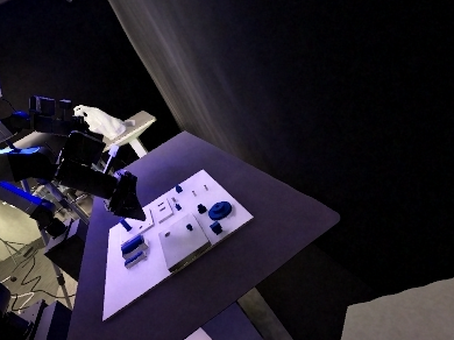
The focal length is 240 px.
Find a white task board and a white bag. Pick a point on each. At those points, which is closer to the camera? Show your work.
White task board: pixel (162, 222), depth ≈ 71.1 cm
White bag: pixel (110, 129), depth ≈ 234.0 cm
Comparison: 71.1 < 234.0
Answer: white task board
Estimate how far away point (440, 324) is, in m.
0.418
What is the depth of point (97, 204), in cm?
112.9
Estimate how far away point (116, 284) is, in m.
0.579
